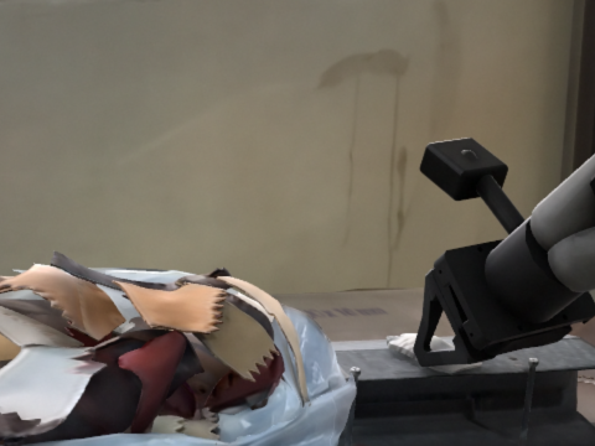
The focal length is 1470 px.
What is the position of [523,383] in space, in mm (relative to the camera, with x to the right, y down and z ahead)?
(166, 118, 1087)

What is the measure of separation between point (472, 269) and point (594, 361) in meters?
0.16

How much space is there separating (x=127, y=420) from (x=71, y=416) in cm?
2.9

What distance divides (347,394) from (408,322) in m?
0.39

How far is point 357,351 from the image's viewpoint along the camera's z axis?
3.430 ft

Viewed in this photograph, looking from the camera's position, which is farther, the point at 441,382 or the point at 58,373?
the point at 441,382

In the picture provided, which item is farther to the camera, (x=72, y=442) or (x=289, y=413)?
(x=289, y=413)

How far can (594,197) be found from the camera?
2.913 feet

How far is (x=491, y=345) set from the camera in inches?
36.59

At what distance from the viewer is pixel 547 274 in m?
0.89

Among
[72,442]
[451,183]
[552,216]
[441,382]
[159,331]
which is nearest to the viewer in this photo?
[72,442]

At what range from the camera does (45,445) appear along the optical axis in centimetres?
72.1

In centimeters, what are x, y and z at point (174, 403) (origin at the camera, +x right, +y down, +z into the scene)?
(-6.6, 9.6, 78.2)

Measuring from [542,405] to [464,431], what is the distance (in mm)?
73

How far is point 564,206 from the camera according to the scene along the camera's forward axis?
891 mm

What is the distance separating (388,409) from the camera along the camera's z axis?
1.06 m

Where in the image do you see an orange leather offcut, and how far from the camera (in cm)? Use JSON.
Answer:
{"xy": [185, 305], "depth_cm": 79.0}

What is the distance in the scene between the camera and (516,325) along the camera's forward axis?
0.92m
